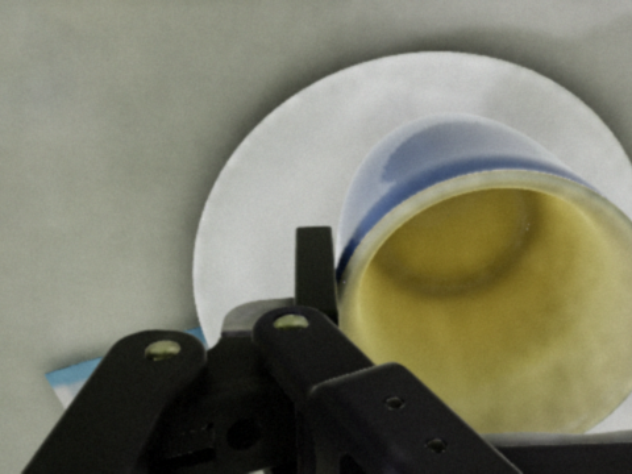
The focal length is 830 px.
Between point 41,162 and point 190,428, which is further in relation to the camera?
point 41,162

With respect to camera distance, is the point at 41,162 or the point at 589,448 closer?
the point at 589,448

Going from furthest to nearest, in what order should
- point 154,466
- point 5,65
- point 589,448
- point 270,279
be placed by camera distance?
point 270,279, point 5,65, point 154,466, point 589,448

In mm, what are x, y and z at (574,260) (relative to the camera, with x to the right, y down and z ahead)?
(58, 5, 186)

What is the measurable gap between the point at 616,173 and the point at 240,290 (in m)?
0.12

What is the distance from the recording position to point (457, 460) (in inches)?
3.40

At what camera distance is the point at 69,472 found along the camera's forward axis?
0.308ft

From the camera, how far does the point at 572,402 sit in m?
0.17

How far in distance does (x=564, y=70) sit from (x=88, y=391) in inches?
7.32

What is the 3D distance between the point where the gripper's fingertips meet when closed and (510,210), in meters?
0.04

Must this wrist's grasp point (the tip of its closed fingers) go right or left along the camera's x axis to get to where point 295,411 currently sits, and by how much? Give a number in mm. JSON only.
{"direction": "left", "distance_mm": 37}

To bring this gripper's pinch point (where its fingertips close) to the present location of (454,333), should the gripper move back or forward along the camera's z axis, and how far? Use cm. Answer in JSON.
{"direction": "forward", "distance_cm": 2.9}

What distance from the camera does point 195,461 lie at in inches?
4.75

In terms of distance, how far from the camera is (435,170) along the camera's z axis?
15.2 centimetres

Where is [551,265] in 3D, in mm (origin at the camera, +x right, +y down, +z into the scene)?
(56, 7, 198)

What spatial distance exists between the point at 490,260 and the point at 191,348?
11.5cm

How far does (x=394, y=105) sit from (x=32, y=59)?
105mm

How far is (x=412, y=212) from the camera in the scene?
0.479 feet

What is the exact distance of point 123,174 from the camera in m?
0.26

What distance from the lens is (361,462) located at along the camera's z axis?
0.09 meters

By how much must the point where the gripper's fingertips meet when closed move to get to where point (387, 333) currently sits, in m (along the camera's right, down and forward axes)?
(-0.017, 0.018, 0.016)

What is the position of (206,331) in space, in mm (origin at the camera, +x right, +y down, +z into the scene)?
(-34, 29, 260)

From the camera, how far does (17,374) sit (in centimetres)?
28.3

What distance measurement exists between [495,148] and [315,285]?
4.7cm

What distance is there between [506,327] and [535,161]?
0.196ft

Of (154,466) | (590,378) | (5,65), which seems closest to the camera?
(154,466)

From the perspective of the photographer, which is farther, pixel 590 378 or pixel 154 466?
pixel 590 378
